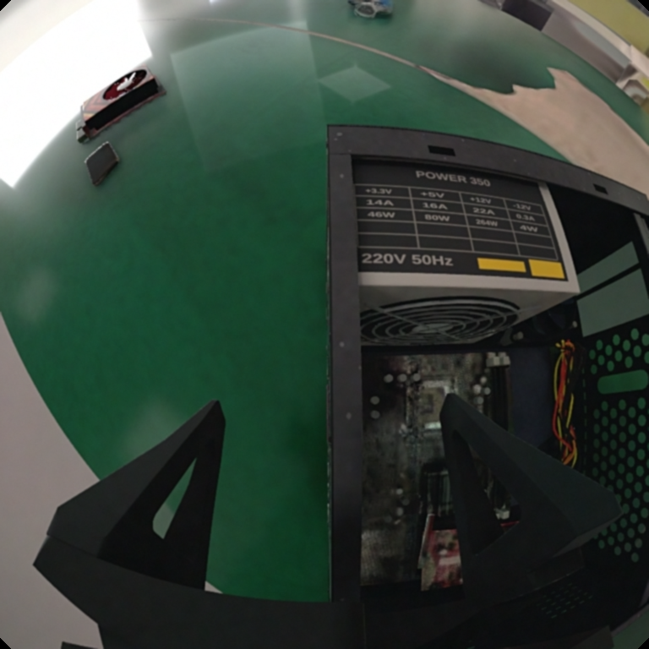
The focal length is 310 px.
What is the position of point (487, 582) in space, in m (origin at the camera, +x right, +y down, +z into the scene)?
(0.051, 0.081, 0.064)

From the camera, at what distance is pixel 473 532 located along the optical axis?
0.271 feet

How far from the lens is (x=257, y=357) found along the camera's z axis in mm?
292

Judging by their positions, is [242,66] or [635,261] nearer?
[635,261]

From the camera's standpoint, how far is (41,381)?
0.282 m

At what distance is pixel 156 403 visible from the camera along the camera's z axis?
0.280 meters

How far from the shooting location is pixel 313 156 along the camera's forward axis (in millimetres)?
352

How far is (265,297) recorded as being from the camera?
1.007ft

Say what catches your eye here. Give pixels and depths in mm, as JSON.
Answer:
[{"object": "dark grey rectangular block", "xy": [100, 166], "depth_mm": 351}, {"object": "graphics card", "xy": [134, 92], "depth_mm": 366}]

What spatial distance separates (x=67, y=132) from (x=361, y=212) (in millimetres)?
707

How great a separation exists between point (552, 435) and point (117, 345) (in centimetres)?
47.8

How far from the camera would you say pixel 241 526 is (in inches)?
9.91

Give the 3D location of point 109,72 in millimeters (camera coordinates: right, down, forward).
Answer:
(-536, -629, 457)

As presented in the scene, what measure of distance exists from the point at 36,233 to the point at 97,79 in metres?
0.491

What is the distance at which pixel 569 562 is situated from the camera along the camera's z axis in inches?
1.81

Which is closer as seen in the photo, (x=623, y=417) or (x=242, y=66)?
(x=623, y=417)

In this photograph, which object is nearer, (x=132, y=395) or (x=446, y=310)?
(x=446, y=310)

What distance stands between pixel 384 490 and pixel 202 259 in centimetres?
29.4
